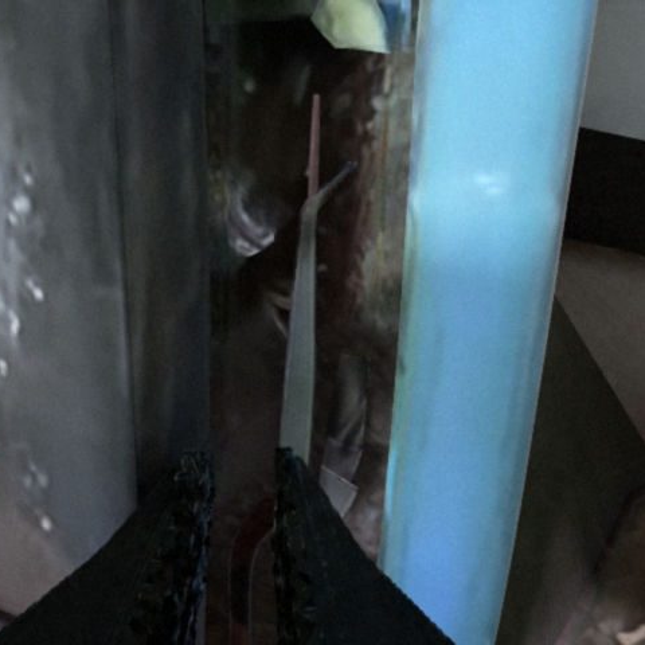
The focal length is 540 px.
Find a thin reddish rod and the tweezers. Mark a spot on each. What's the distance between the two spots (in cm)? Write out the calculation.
Thin reddish rod: pixel (313, 137), depth ≈ 14.1 cm
Tweezers: pixel (300, 340), depth ≈ 15.0 cm
Gap across the image ≈ 5.4 cm
Depth gap = 15.0 − 14.1 = 0.9 cm
Distance = √(gap across the image² + depth gap²) = √(5.4² + 0.9²) = 5.5 cm
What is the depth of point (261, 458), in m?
0.177
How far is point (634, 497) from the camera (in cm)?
11.7
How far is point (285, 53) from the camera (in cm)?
14.2
